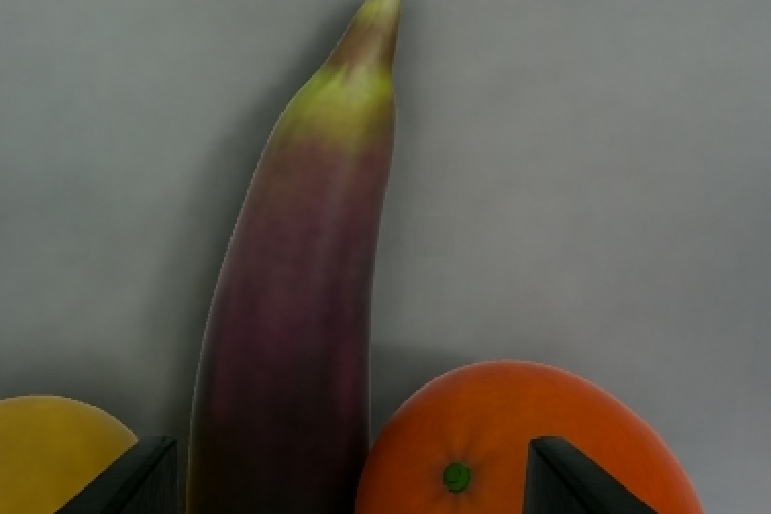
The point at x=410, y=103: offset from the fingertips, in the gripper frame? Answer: right by 1.7 cm, up by 5.1 cm and forward by 8.8 cm
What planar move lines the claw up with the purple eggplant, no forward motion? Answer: left by 1.0 cm and up by 2.0 cm
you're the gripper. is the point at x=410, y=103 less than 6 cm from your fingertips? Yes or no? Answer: no
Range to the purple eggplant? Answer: 16.0 cm
